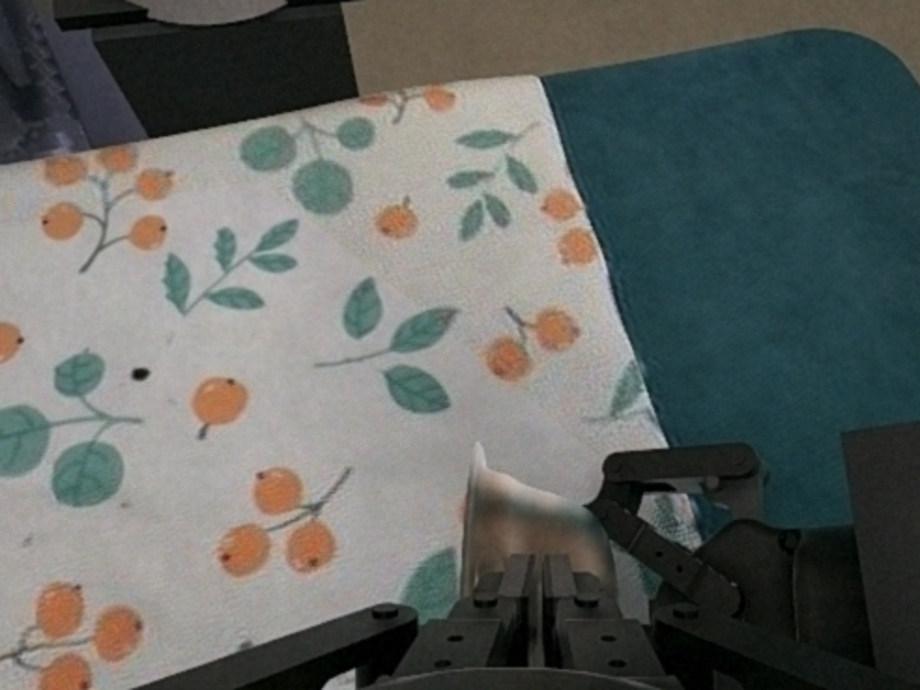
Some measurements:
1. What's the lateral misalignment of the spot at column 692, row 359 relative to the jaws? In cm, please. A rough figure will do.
8 to the right
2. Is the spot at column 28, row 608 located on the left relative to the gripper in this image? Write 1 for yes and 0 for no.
1
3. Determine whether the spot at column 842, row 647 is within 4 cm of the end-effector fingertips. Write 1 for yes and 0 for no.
0
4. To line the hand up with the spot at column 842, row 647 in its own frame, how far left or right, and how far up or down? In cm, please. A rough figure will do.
8 to the right, 2 down
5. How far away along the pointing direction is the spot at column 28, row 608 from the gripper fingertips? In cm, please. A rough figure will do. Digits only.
11
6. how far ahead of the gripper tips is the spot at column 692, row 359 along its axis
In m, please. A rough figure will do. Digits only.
0.19
